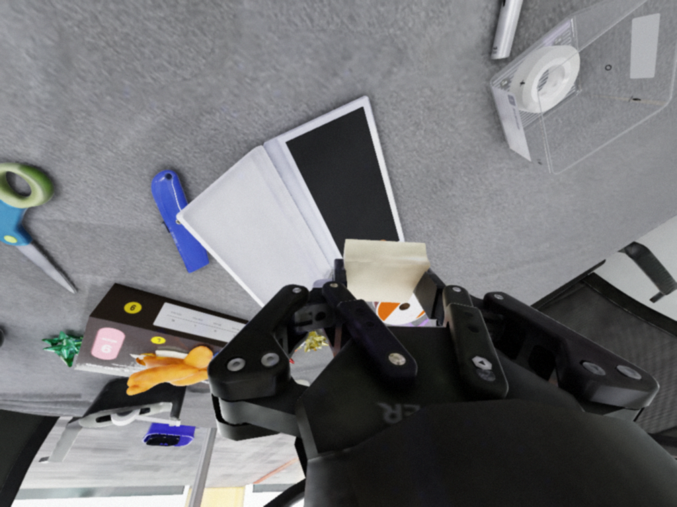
| the black glove box at 118,335 depth estimate (m) | 0.316 |
| dist the marker at 514,7 to the cream block at 387,272 (m) | 0.252 |
| depth reading for the orange glove at 197,366 (m) | 0.369 |
| closer: the cream block at 387,272 or the marker at 514,7 | cream block |
| camera range to the point at 337,79 (m) | 0.229 |
| lens-to-point at 584,202 distance (m) | 0.363 |
| viewer distance to the point at 222,298 (m) | 0.379 |
| estimated depth of the point at 229,424 (m) | 0.075 |
